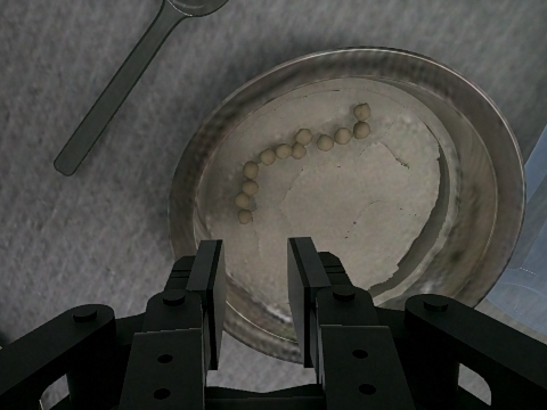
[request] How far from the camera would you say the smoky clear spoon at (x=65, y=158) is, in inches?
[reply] 8.6 inches or so.
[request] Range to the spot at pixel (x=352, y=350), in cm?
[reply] The camera is 8.5 centimeters from the spot at pixel (x=352, y=350).
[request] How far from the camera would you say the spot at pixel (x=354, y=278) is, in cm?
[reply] That's 23.1 centimeters.
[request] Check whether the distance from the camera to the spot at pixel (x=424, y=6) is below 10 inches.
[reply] Yes.
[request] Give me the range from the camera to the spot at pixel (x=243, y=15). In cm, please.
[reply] About 20.2 centimeters.
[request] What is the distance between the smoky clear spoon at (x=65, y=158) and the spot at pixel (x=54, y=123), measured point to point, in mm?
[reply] ~16 millimeters
